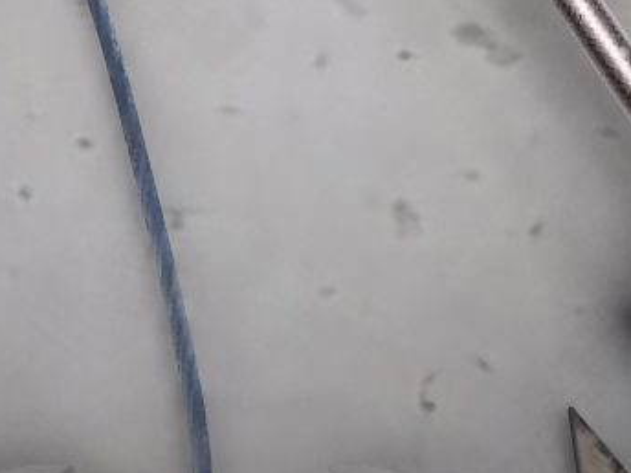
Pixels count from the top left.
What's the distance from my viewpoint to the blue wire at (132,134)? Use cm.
15.0 centimeters.

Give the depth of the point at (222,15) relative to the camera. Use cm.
15.6 centimeters.

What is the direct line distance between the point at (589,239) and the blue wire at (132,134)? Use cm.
5.2 centimeters.

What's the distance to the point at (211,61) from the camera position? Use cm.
15.5 centimeters.

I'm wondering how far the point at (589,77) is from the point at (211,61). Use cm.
4.3 centimeters.

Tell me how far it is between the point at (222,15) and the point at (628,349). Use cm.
5.9 centimeters.

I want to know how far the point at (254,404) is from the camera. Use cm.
14.6 centimeters.

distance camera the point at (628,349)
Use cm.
14.9 centimeters.

